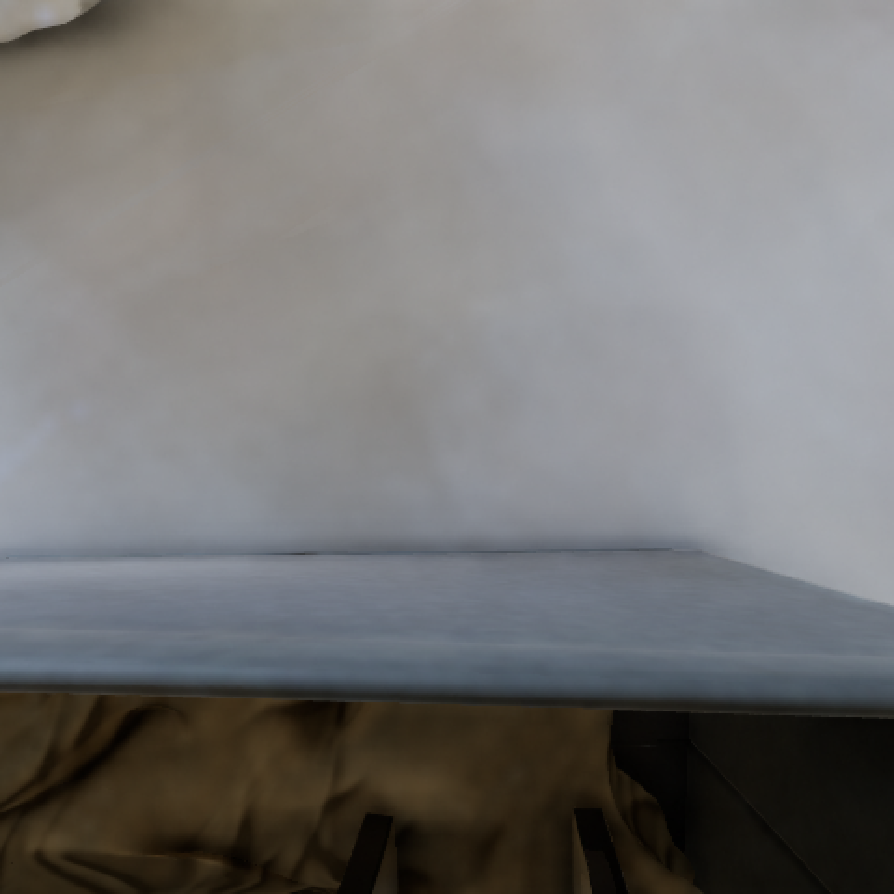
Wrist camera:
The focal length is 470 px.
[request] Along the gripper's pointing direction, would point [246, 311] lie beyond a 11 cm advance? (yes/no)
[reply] no
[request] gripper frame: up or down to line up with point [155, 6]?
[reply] up
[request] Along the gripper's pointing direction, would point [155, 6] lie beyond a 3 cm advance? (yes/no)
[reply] yes
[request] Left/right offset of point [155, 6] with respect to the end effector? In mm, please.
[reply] left 142 mm
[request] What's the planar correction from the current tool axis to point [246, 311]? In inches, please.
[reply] left 3.9 in, then up 6.4 in
